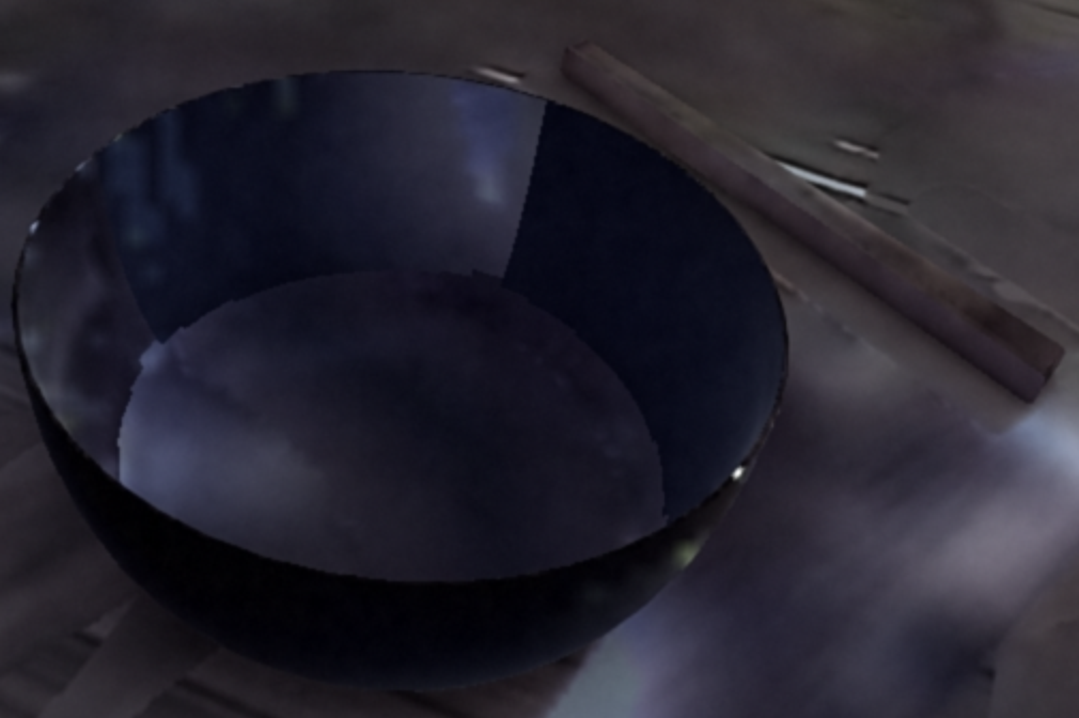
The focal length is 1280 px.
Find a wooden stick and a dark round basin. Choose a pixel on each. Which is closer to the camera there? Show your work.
Wooden stick: at (874, 268), depth ≈ 53.7 cm
Dark round basin: at (278, 347), depth ≈ 47.5 cm
Depths: 47.5 < 53.7
Closer: dark round basin
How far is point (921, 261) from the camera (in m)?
0.538
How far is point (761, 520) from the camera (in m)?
0.444
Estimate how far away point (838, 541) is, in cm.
44.1
